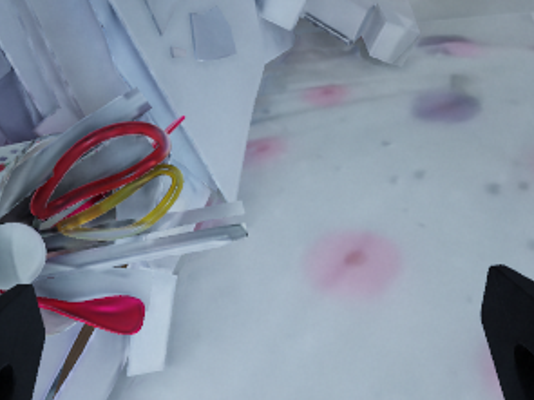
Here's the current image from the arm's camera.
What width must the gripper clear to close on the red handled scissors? 9.3 cm wide.
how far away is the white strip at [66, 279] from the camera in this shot It's roughly 37.6 cm from the lens.
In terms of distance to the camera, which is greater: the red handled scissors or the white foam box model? The white foam box model is farther.
